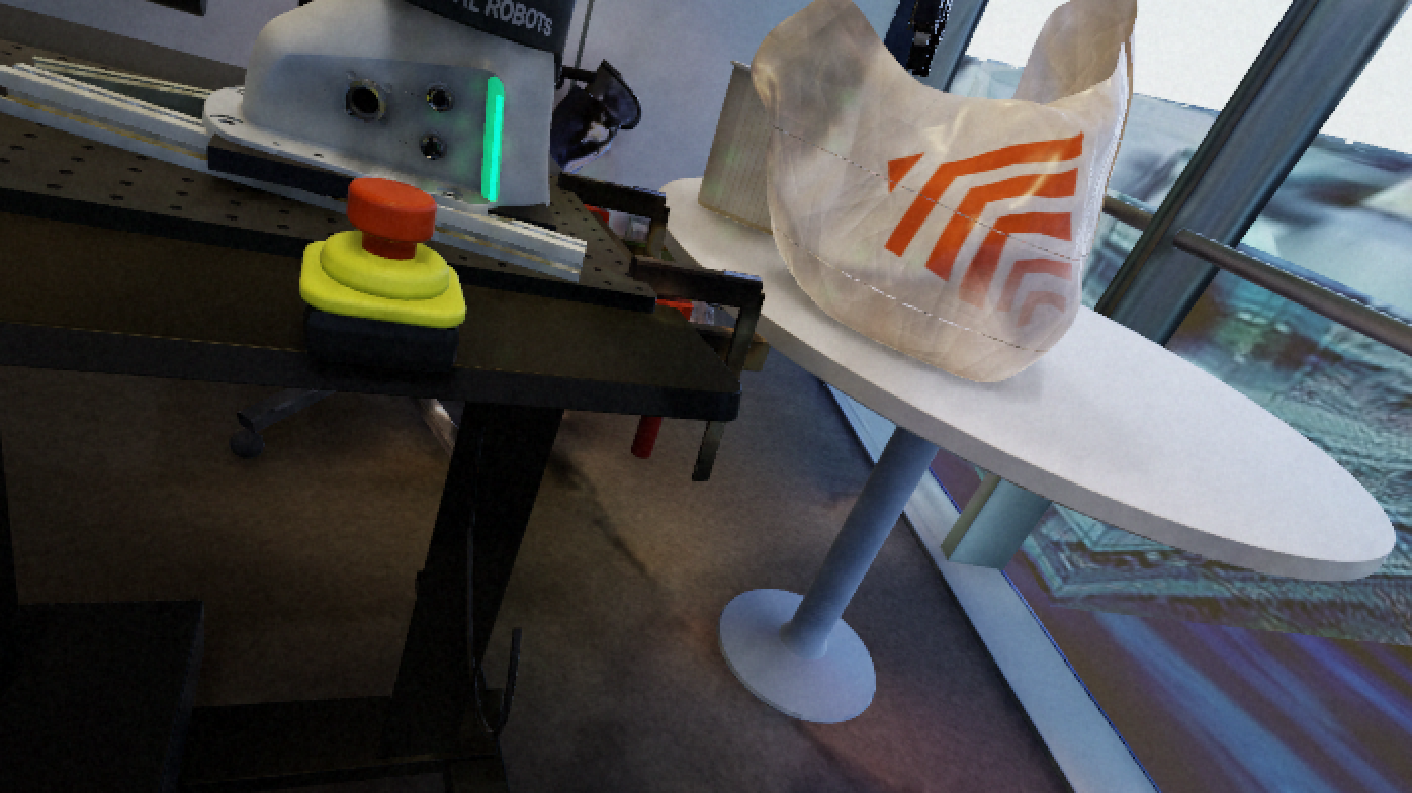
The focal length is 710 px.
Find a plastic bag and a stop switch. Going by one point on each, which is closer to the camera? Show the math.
Plastic bag: pixel (891, 199), depth ≈ 64.7 cm
Stop switch: pixel (367, 320), depth ≈ 33.1 cm
Depths: 33.1 < 64.7
Closer: stop switch
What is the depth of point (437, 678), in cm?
81.5
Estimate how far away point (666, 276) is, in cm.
54.8
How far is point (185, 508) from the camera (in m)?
1.186
